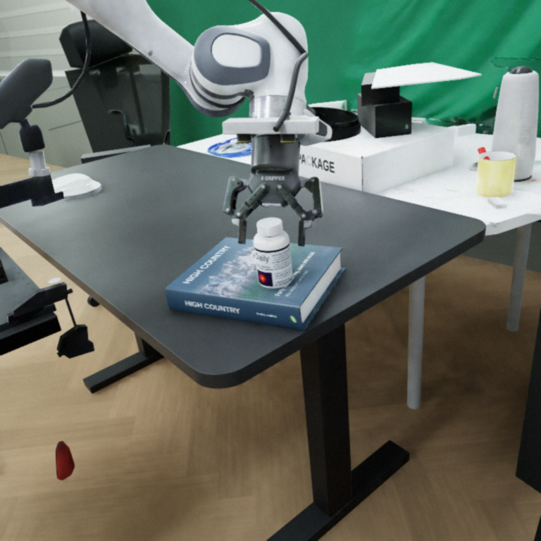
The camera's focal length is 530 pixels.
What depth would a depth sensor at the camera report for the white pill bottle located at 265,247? 78.9 centimetres
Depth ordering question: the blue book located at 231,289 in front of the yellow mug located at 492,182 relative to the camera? yes
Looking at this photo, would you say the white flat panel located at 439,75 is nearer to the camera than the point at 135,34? no
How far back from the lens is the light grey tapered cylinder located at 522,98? 124.4 centimetres
